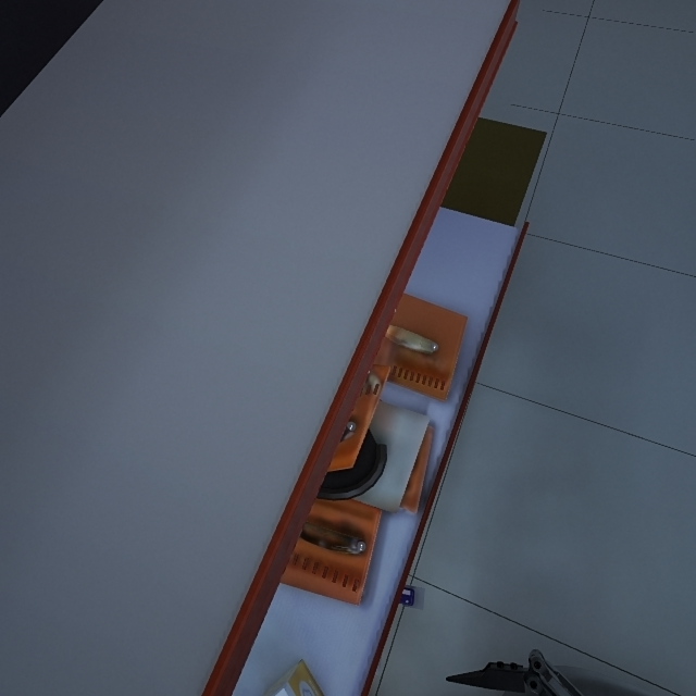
Along the camera's viewing axis, pixel (368, 394) is 22 inches out.
Measured in 3D, the distance from pixel (429, 350) to pixel (384, 362) is 3 inches.
The camera is separated from pixel (429, 350) by 25 inches.
